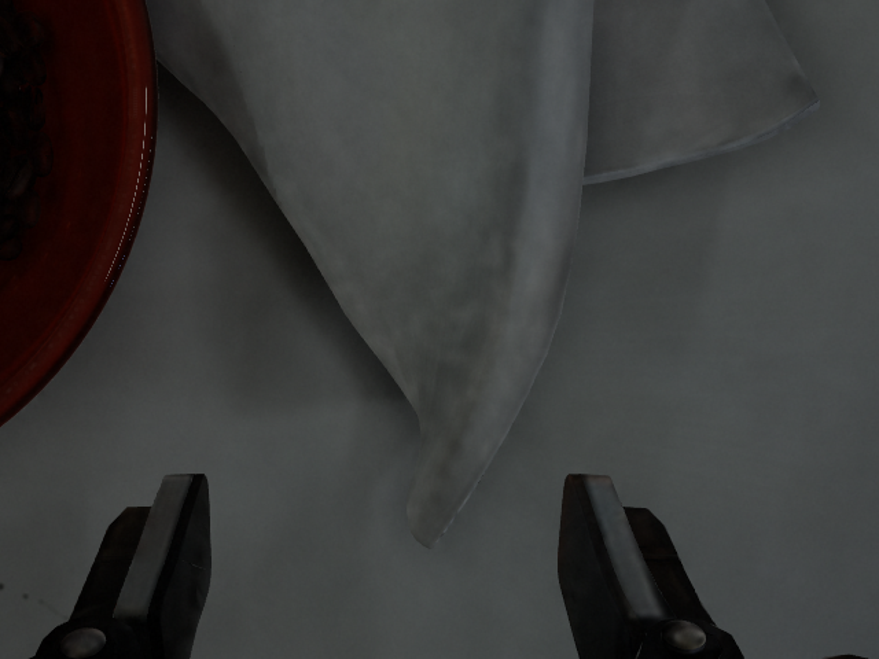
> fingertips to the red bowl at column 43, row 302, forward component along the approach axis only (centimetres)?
about 7.1 centimetres
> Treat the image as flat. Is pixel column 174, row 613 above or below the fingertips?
below
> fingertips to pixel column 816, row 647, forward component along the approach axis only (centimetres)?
about 5.9 centimetres
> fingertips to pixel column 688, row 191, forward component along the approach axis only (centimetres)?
about 10.4 centimetres
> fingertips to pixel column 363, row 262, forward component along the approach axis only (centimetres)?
about 6.6 centimetres
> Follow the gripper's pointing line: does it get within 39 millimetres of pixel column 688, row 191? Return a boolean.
false
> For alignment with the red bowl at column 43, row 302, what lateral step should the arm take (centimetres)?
left by 7.8 centimetres
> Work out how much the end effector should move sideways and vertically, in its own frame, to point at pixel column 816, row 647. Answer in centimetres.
right by 10.9 centimetres, down by 8.3 centimetres
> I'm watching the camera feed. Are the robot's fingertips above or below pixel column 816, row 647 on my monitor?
above
